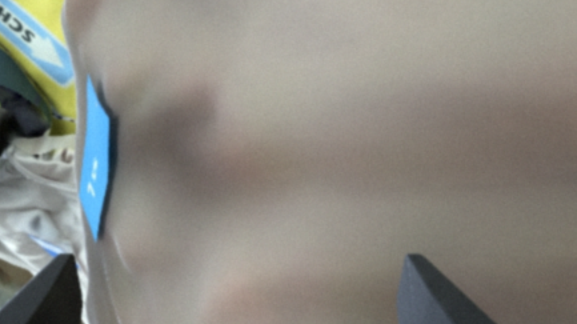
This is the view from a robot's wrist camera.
After going 0.025 meters forward, am I still short of the spot at (451, 80)? yes
The spot at (241, 251) is how far from the camera, in metres? 0.283 meters
The spot at (451, 80) is on the left or the right of the end effector? right
Compute the distance along the gripper's forward axis from the finger tips to the spot at (105, 232). Use metres. 0.227 meters
Could you work out how far sideways the hand needs to shift to line up with the spot at (105, 232), in metres? left by 0.082 meters
